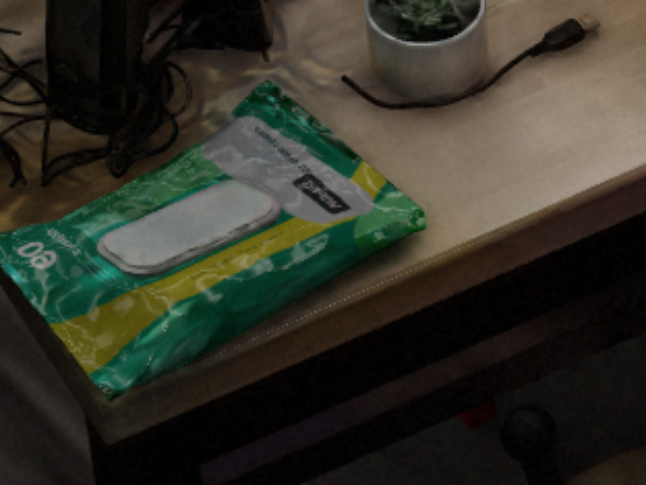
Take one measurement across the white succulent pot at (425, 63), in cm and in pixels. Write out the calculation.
True size: about 8.0 cm
Opposite edges: (366, 31), (488, 31)
Size in pixels = 488 - 366 = 122 px
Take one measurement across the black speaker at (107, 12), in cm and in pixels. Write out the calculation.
True size: about 6.8 cm
Opposite edges: (45, 10), (148, 14)
Size in pixels = sqrt((148 - 45)^2 + (14 - 10)^2) = 103 px
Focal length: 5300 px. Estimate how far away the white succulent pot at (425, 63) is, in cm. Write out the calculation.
Depth = focal length * true size / size in pixels = 5300 * 8.0 / 122 = 347.5 cm
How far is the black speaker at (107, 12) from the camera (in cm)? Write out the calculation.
Depth = focal length * true size / size in pixels = 5300 * 6.8 / 103 = 349.9 cm
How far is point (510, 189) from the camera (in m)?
3.44
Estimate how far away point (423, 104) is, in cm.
349.5
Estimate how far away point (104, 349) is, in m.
3.33
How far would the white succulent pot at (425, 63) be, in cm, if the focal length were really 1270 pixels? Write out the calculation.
Depth = focal length * true size / size in pixels = 1270 * 8.0 / 122 = 83.3 cm
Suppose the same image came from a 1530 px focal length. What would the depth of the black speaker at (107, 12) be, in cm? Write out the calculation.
Depth = focal length * true size / size in pixels = 1530 * 6.8 / 103 = 101.0 cm
